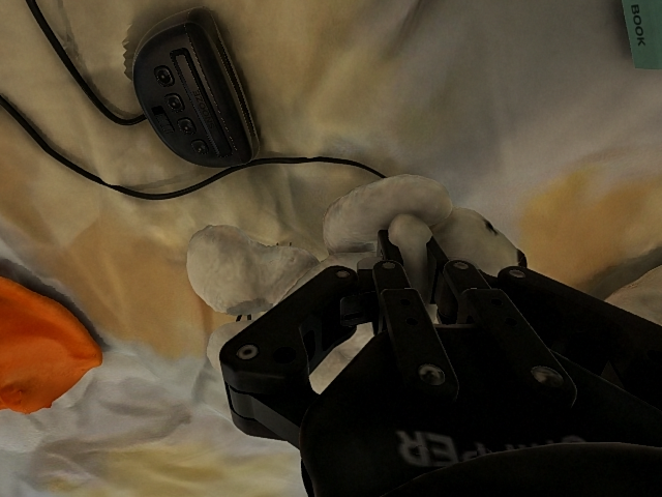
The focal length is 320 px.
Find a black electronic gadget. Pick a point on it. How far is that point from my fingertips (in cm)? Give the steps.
Where the fingertips would meet: at (402, 246), depth ≈ 16.9 cm
Black electronic gadget: at (182, 125), depth ≈ 22.0 cm
Ahead = object depth - fingertip depth = 22.0 - 16.9 = 5.1 cm
Right of the fingertips ≈ -14.0 cm
Down from the fingertips ≈ -8.4 cm
Total distance = sqrt(ahead^2 + right^2 + down^2) = sqrt(5.1^2 + (-14.0)^2 + (-8.4)^2) = 17.1 cm
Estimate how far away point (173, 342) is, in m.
0.378
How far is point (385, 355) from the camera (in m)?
0.085
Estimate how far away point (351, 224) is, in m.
0.174
